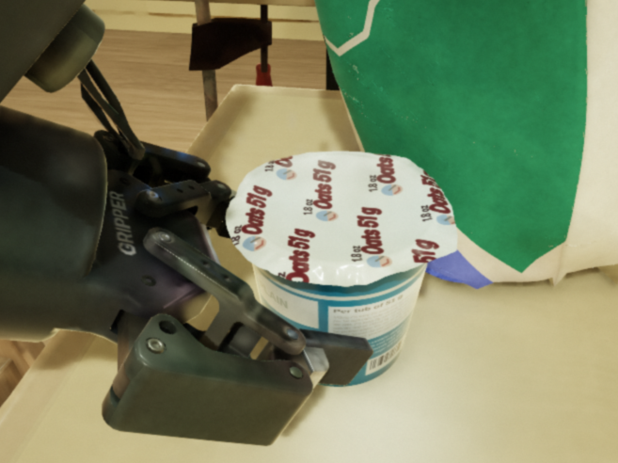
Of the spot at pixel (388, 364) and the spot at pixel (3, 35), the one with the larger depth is the spot at pixel (388, 364).
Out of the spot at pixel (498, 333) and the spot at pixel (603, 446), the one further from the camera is the spot at pixel (498, 333).
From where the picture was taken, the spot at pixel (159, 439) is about 9.3 inches away.
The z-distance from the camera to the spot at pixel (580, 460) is 8.9 inches.
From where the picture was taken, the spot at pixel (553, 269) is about 11.4 inches away.
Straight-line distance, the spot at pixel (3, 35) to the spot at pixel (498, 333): 10.1 inches.
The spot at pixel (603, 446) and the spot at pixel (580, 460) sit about 0.5 inches from each other.
